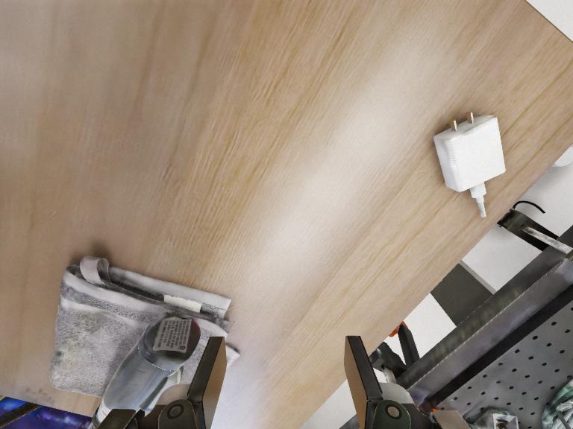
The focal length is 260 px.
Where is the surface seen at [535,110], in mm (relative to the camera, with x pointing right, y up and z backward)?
(203, 85, -214)

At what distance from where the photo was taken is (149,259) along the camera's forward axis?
264 mm

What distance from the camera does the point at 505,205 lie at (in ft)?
0.82

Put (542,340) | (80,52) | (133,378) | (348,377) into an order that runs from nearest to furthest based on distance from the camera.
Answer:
1. (348,377)
2. (80,52)
3. (133,378)
4. (542,340)

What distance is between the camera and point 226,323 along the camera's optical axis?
0.30 meters

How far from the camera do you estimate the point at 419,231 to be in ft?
0.85

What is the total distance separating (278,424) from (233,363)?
0.15 m

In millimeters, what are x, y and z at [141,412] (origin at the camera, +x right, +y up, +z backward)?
(-176, -241, -318)

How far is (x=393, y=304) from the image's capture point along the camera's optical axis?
0.974 feet

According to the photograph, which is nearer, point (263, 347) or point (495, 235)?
point (263, 347)

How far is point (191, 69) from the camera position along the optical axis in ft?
0.64

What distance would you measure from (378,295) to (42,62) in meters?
0.36

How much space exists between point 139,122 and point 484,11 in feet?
0.88

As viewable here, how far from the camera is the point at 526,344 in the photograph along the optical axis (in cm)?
30.6

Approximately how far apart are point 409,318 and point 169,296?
1299 millimetres

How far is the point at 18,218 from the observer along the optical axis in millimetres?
242

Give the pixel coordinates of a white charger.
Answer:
(464, 150)

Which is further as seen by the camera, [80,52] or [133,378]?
[133,378]
